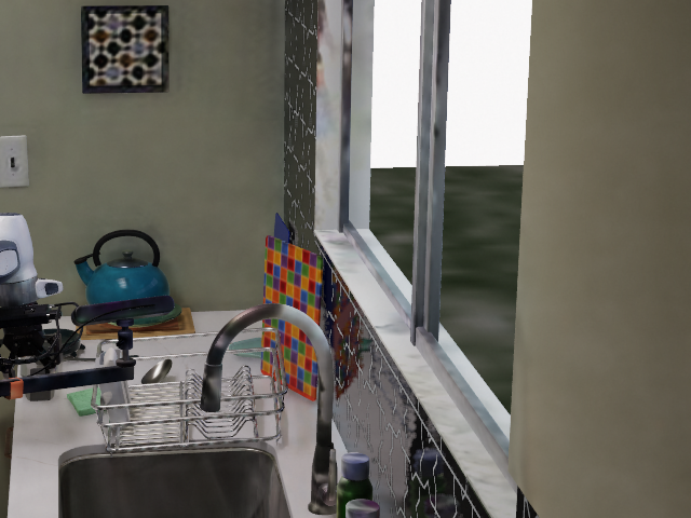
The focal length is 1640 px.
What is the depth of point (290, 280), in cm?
350.3
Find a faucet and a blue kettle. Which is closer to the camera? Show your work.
Faucet: pixel (213, 390), depth ≈ 282.8 cm
Blue kettle: pixel (127, 273), depth ≈ 387.1 cm
Comparison: 282.8 < 387.1
Answer: faucet
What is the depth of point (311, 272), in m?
3.431
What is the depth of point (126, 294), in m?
3.854
